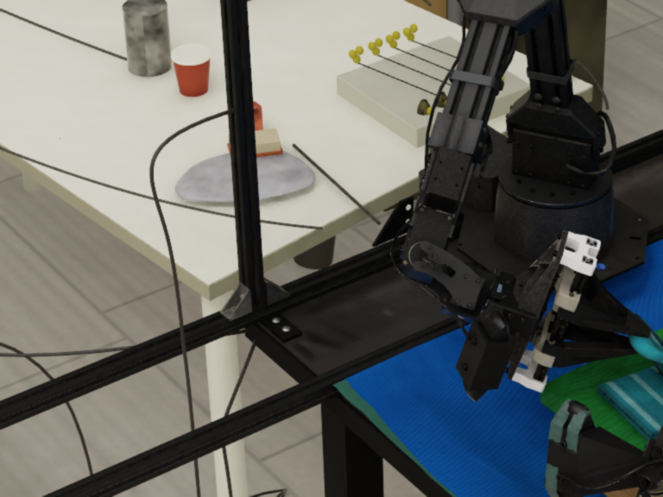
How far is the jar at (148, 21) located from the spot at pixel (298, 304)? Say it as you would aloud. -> sixty-one centimetres
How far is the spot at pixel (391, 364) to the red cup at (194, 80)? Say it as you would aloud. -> sixty-nine centimetres
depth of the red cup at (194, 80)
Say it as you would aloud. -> two hundred sixty-four centimetres
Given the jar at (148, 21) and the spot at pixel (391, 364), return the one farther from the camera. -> the jar at (148, 21)
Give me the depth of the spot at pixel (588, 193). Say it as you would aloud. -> two hundred eighteen centimetres
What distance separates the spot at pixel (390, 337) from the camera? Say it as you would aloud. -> two hundred seventeen centimetres
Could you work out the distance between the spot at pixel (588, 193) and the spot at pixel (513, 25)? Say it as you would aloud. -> thirty-three centimetres
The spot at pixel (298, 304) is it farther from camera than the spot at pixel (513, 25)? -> yes
